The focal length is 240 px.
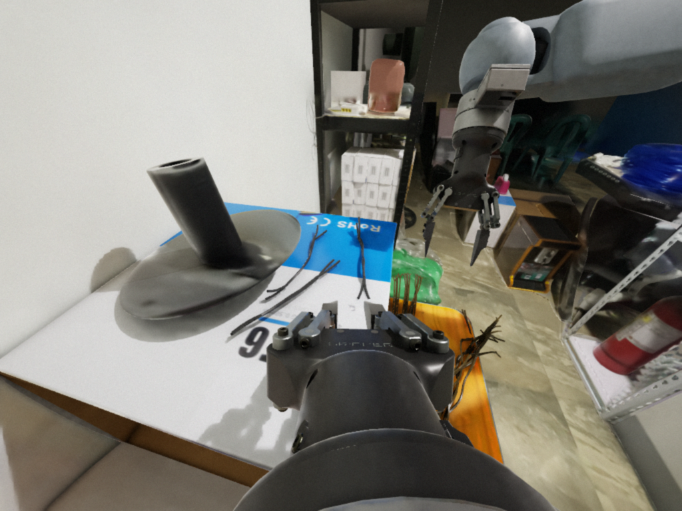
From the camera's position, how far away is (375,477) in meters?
0.033

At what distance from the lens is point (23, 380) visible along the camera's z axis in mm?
220

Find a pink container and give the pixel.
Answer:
(379,84)

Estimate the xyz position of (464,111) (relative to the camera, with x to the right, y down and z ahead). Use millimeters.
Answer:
(183, -214, 349)

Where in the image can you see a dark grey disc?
(244,259)

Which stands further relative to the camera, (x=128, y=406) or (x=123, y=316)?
(x=123, y=316)

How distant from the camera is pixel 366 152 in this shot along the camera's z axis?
1072mm

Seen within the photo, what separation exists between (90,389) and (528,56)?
618mm

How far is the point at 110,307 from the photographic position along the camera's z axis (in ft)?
0.925

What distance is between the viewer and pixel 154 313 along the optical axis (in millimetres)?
241

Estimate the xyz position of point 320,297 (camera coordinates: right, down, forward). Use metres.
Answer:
(-0.027, 0.054, 0.298)

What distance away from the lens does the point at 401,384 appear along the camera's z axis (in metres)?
0.072

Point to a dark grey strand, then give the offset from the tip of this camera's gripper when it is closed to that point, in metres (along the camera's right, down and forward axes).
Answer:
[315, 279], offset (-0.044, -0.016, 0.079)

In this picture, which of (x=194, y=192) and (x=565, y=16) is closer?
(x=194, y=192)

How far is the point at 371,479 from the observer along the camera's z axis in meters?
0.032

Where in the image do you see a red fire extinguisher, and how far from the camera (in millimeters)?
(662,321), 922 millimeters

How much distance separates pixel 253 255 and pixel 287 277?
56mm

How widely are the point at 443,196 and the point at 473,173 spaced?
51 mm

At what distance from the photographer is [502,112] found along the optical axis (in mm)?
326

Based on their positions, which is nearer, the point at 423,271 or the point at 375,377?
the point at 375,377

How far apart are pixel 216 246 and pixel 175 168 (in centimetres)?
9.4
